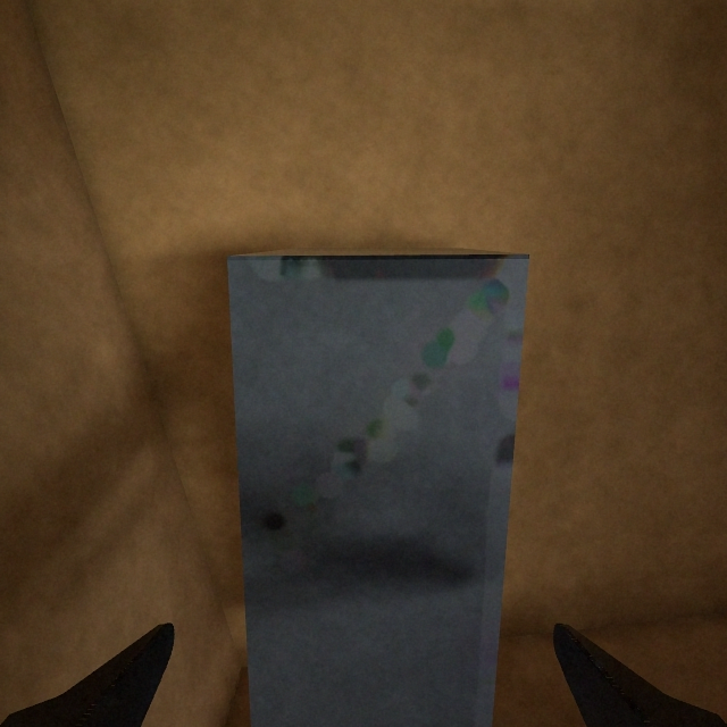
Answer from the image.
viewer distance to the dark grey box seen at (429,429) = 4.9 inches
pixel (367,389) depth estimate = 4.8 inches
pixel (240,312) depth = 4.7 inches
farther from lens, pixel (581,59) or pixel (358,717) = pixel (581,59)
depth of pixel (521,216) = 8.2 inches
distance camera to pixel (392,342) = 4.7 inches
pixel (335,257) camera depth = 4.5 inches
